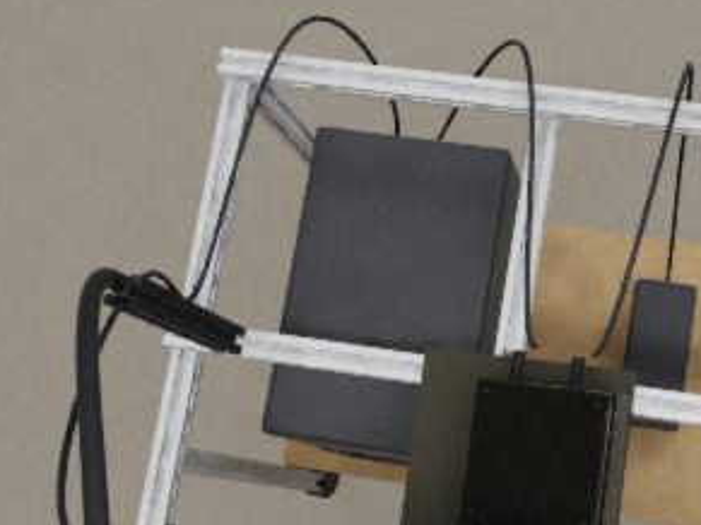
Measured from the camera, pixel <461, 150> sits behind pixel <519, 393> by 193 mm.
A straight line from pixel <605, 487> to pixel <309, 314> would be 293 mm long.
Of pixel <605, 487> and pixel <574, 338>, the one with the larger depth is pixel <574, 338>.
In the comparison between pixel <309, 314> and pixel <535, 456>, the closer to the camera is pixel <535, 456>.
The camera depth at pixel <437, 287> is 1083 mm.
The direct distance between pixel <519, 393> and pixel <461, 150> works out to 261 mm.
